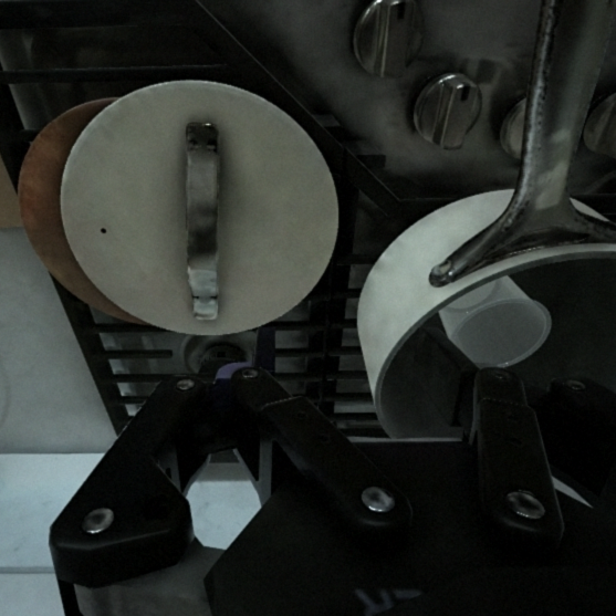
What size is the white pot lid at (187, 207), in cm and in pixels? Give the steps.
True size ≈ 19.6 cm
Endpoints: (61, 207), (338, 207)
Size in pixels = 338 − 61 = 277 px
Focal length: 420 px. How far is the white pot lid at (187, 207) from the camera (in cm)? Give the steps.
Depth = focal length × true size ÷ size in pixels = 420 × 19.6 ÷ 277 = 29.7 cm
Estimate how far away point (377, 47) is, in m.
0.264
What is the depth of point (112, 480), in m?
0.082
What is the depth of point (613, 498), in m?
0.103
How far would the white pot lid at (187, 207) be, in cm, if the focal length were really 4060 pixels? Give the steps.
Depth = focal length × true size ÷ size in pixels = 4060 × 19.6 ÷ 277 = 287.3 cm
